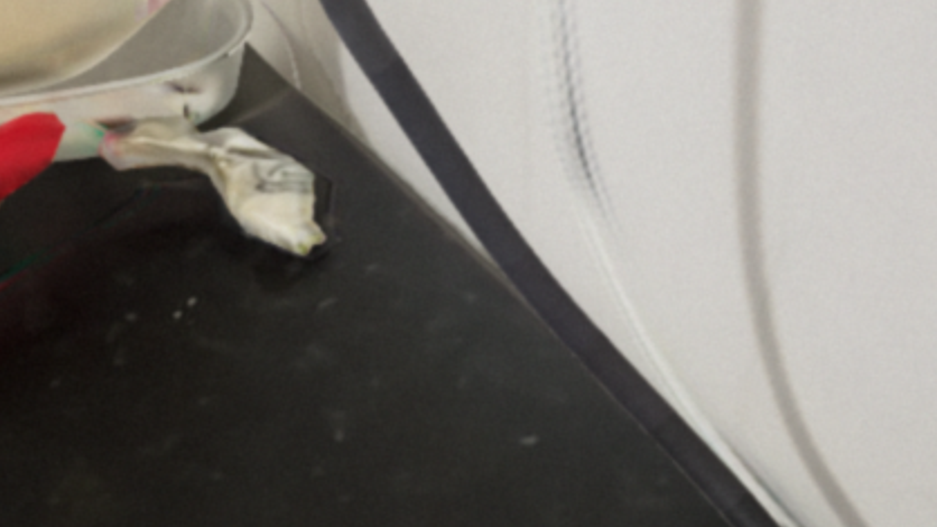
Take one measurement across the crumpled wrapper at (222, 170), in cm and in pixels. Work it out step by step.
True size ≈ 11.0 cm
Endpoints: (125, 123), (313, 214)
Size in pixels = √((313 - 125)² + (214 - 123)²) = 209 px
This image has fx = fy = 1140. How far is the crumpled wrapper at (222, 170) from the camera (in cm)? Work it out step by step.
Distance = focal length × true size / size in pixels = 1140 × 11.0 / 209 = 60.0 cm
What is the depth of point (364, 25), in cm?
31.3
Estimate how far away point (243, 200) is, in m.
0.561
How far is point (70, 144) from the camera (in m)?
0.587
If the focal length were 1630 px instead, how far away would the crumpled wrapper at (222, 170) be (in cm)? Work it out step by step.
Distance = focal length × true size / size in pixels = 1630 × 11.0 / 209 = 85.8 cm
